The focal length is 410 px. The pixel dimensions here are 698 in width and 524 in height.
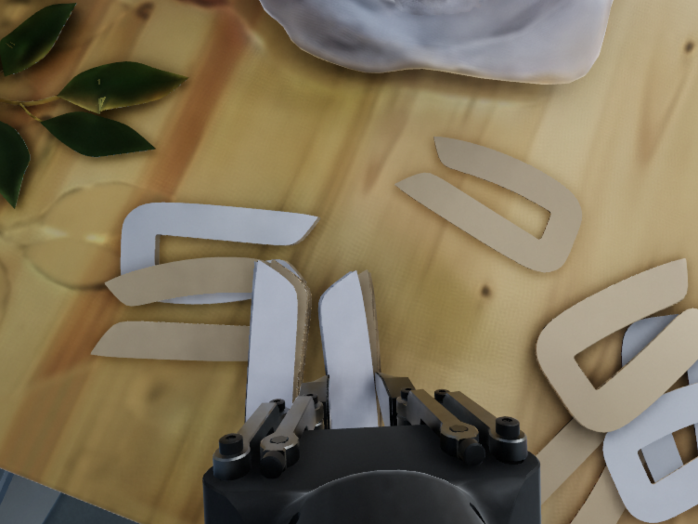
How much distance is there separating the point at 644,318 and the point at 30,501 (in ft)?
3.88

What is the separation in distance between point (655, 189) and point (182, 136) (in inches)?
13.04

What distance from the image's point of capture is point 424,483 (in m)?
0.08

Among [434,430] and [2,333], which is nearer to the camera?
[434,430]

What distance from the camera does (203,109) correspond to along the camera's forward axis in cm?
28.3

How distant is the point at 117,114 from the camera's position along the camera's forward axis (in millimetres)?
279

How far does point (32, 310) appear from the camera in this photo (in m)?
0.26

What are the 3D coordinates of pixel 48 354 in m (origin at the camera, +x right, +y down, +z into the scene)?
(-0.188, 0.058, 0.256)

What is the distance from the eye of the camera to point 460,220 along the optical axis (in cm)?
27.7

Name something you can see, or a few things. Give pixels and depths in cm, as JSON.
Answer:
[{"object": "green leafy branch", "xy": [96, 129], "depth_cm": 27.2}]

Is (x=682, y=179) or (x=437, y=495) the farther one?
(x=682, y=179)

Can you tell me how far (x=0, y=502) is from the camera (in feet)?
2.89

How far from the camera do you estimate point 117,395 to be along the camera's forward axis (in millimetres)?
254

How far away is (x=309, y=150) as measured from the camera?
11.10 inches

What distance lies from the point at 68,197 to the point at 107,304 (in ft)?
0.25

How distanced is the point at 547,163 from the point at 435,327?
140mm

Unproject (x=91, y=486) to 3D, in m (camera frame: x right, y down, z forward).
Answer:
(-0.155, 0.135, 0.246)

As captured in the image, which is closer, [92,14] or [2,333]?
[2,333]
